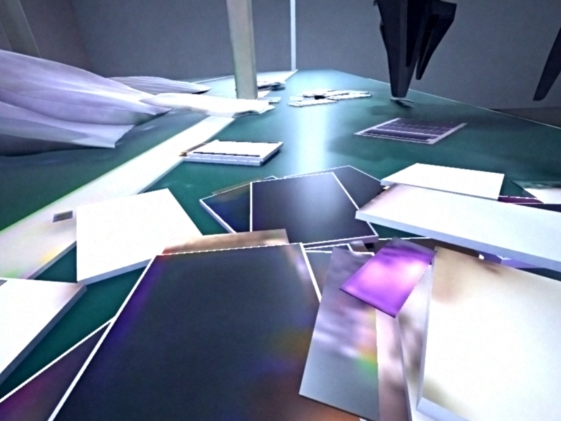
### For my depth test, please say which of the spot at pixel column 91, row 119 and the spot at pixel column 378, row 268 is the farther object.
The spot at pixel column 91, row 119.

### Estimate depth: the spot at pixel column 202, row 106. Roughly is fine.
0.36 m.

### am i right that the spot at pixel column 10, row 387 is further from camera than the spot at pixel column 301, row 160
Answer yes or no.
No.

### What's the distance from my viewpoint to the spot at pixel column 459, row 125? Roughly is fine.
0.28 m.

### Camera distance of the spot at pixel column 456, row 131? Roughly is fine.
0.27 m.

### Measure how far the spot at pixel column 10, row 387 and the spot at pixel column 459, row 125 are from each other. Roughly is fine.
0.35 m.

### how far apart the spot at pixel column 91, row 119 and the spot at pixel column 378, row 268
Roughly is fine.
0.34 m.

